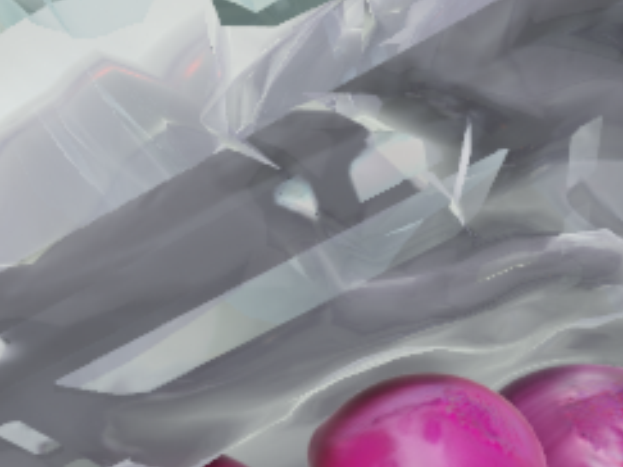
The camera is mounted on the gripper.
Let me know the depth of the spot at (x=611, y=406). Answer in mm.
Roughly 230mm
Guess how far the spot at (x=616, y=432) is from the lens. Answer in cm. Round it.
Roughly 22cm
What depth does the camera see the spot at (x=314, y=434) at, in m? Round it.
Roughly 0.22m
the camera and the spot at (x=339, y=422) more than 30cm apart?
Nope
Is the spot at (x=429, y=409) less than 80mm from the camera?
Nope
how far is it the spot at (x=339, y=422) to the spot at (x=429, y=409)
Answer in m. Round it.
Roughly 0.03m
